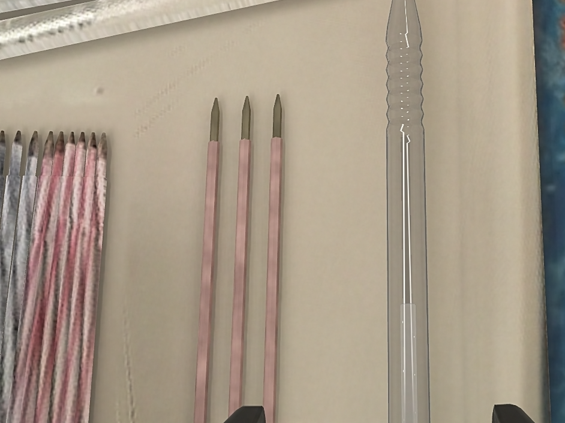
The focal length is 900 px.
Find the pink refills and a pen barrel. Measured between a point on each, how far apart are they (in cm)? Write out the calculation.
Pink refills: pixel (66, 356), depth ≈ 21.3 cm
Pen barrel: pixel (102, 16), depth ≈ 23.1 cm
Difference in the image plane ≈ 8.3 cm
Depth difference = 23.1 - 21.3 = 1.8 cm
Straight-line distance = √(difference in the image plane² + depth difference²) = √(8.3² + 1.8²) = 8.5 cm
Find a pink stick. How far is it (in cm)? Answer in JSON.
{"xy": [236, 403], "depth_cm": 20.8}
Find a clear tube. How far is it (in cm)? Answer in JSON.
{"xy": [403, 213], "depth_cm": 21.4}
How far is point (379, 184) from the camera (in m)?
0.226
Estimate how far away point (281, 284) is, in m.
0.219
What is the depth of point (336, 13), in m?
0.240
